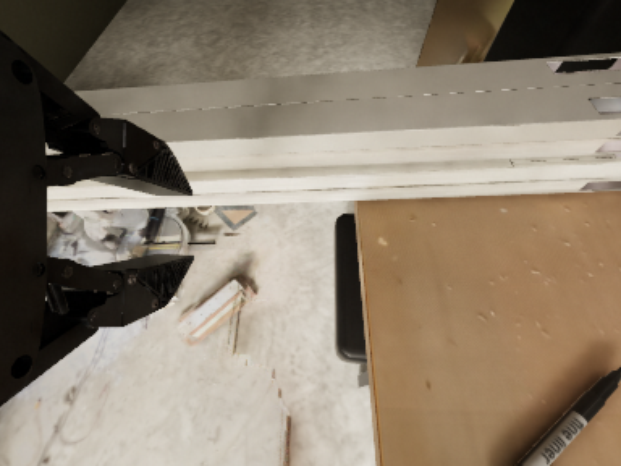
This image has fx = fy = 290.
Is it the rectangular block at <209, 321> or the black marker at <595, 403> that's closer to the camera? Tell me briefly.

The black marker is the nearer one.

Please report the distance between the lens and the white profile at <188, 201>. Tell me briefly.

The depth is 30.4 cm.

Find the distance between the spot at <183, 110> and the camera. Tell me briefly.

I'd estimate 27.2 cm.

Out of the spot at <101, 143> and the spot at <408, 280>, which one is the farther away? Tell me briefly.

That's the spot at <408, 280>.

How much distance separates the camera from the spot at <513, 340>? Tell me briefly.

About 25.1 cm.

